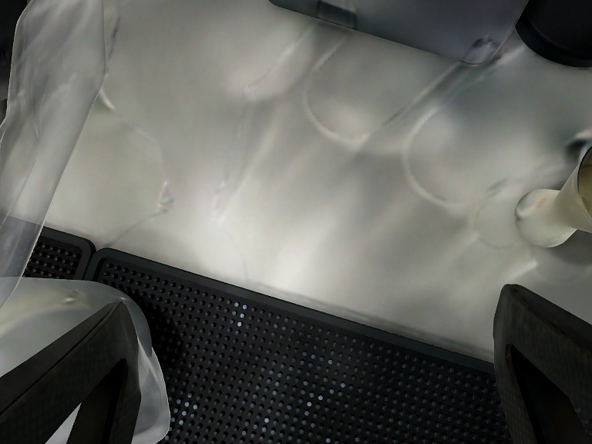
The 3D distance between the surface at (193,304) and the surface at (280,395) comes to 0.090 m.
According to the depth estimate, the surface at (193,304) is 0.340 m from the camera.
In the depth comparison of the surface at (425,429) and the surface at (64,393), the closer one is the surface at (64,393).
